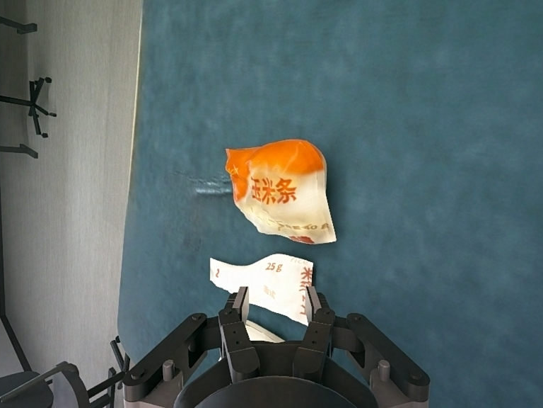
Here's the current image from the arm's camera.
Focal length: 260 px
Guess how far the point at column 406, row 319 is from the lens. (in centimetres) Somewhere near 21.2 cm.
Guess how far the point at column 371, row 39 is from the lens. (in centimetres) Somewhere near 21.2 cm.
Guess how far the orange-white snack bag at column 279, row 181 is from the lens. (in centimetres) Somewhere near 19.5 cm.
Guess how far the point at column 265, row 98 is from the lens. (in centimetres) Somewhere near 27.9 cm.
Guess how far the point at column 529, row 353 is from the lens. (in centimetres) Somewhere near 16.8 cm.
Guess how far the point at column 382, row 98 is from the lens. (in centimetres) Somewhere near 21.0 cm.
